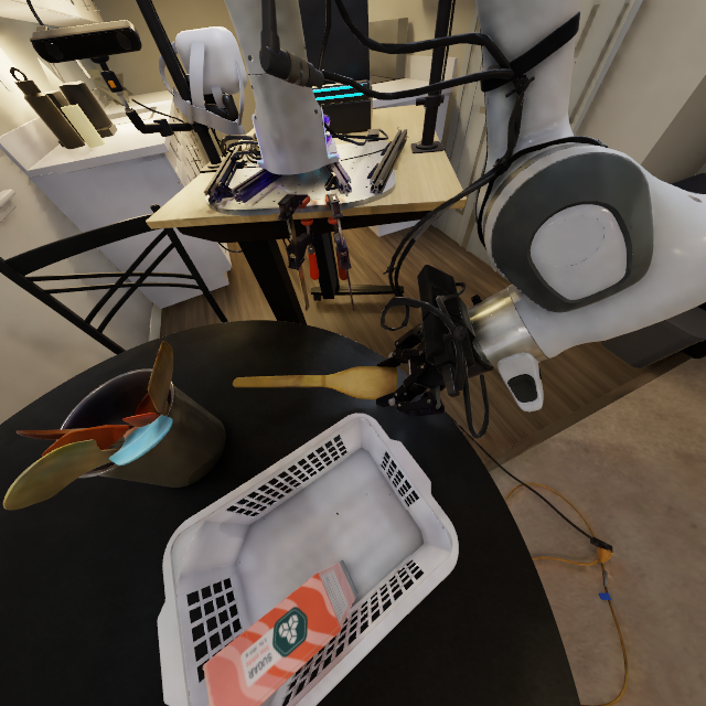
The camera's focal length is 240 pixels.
the headset located at 203,56 distance to camera (meters)	0.573
range to the olive-beige utensil located at 32,488 (meters)	0.193
the pink sugar box located at 266,662 distance from lens (meters)	0.176
true distance the wooden spatula located at 159,391 to the headset located at 203,56 (meters)	0.825
